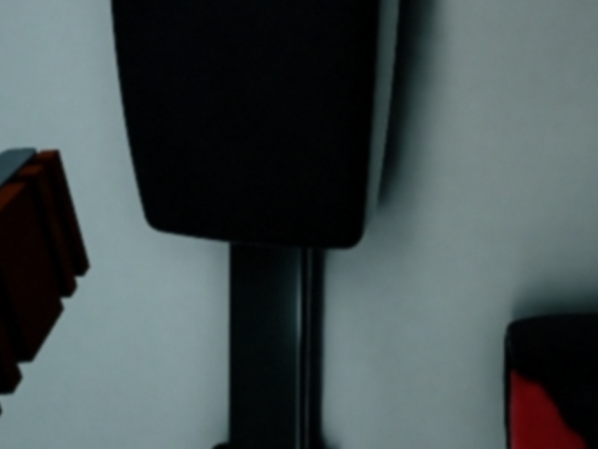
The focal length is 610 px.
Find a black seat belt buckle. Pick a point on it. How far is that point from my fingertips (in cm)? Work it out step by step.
Where the fingertips would meet: pixel (362, 191), depth ≈ 7.4 cm
Black seat belt buckle: pixel (239, 56), depth ≈ 10.4 cm
Ahead = object depth − fingertip depth = 10.4 − 7.4 = 3.0 cm
Right of the fingertips ≈ -2.1 cm
Down from the fingertips ≈ -2.0 cm
Distance = √(ahead² + right² + down²) = √(3.0² + (-2.1)² + (-2.0)²) = 4.2 cm
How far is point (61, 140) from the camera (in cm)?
14.7
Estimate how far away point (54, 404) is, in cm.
15.6
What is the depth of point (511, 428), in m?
0.12
